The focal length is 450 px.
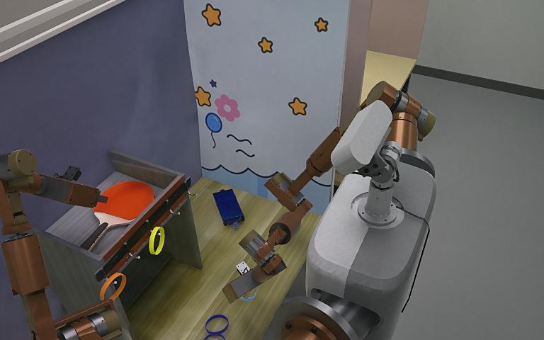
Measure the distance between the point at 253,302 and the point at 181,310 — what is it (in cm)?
21.3

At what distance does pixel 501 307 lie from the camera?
217.3 cm

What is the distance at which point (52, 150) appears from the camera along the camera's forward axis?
3.682 feet

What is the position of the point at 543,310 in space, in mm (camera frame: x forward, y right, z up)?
(2154, 1286, -666)

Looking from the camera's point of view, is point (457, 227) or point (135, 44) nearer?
point (135, 44)

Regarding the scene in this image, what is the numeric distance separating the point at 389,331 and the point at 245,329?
1.997 ft

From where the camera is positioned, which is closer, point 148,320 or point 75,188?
point 75,188

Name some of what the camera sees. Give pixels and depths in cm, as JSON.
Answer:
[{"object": "blue toy cart", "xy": [229, 199], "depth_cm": 164.6}, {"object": "orange wristband", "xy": [115, 275], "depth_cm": 103.0}, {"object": "yellow wristband", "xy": [151, 244], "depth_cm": 111.8}]

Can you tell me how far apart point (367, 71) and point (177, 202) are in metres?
1.562

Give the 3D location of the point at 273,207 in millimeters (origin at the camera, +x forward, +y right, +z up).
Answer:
(1673, 4, -137)

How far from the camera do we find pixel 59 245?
104.4 cm

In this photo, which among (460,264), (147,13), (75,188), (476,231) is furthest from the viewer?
(476,231)

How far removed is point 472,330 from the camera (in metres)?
2.084

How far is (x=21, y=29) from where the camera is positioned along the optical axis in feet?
3.273

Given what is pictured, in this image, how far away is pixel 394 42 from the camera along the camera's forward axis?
253.0 cm

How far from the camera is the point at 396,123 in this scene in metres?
1.059

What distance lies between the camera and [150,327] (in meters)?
1.311

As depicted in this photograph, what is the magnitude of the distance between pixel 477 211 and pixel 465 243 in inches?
11.04
